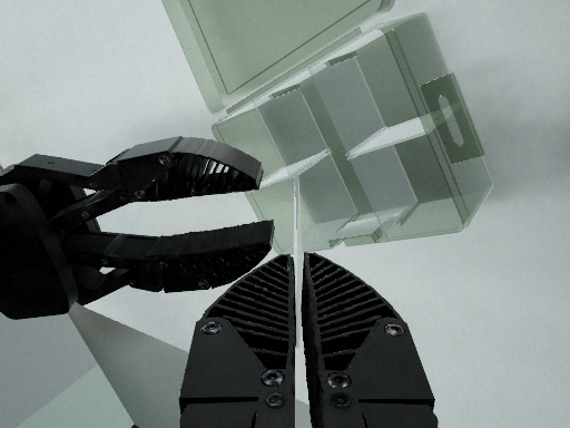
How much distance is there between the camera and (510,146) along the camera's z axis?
0.776ft

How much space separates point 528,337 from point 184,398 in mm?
275

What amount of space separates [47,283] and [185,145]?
0.111 meters

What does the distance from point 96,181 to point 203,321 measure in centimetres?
14.0

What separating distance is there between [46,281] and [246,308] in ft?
0.547

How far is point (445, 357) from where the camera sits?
1.130 feet

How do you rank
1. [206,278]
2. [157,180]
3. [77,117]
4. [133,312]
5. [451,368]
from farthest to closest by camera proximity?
[133,312] → [77,117] → [451,368] → [206,278] → [157,180]

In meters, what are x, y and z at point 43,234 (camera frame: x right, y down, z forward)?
(-0.129, 0.011, 0.227)

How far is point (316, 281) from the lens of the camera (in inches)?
5.38

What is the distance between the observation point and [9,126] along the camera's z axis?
750mm

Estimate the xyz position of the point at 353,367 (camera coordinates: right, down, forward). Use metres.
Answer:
(0.016, 0.036, 0.099)

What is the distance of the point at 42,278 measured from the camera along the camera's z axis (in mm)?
236

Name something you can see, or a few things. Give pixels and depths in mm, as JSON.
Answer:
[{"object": "short clear divider", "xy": [403, 128], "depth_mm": 246}, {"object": "long clear divider", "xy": [357, 108], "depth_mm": 259}]

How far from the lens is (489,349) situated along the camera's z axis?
0.313 metres

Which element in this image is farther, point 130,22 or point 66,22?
point 66,22

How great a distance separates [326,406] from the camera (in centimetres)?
8.7

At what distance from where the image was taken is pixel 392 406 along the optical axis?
0.088m

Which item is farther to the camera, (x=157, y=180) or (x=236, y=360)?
(x=157, y=180)
